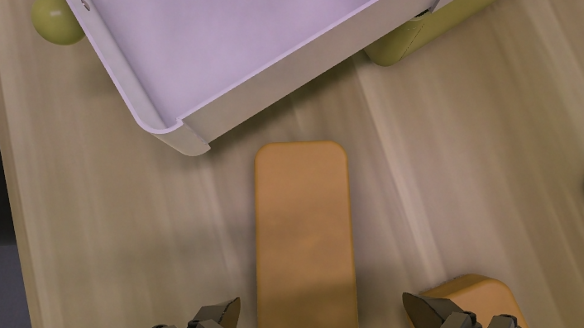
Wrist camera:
Question: Which one is farther, camera-wise: the orange glasses case at (313, 211) or the spot at pixel (501, 73)?
Answer: spot at pixel (501, 73)

Question: Which one is farther, camera-wise: the spot at pixel (267, 291) or the spot at pixel (481, 17)?
Answer: spot at pixel (481, 17)

Question: Camera distance of the spot at pixel (117, 311) (centimeters)?
Answer: 29.4

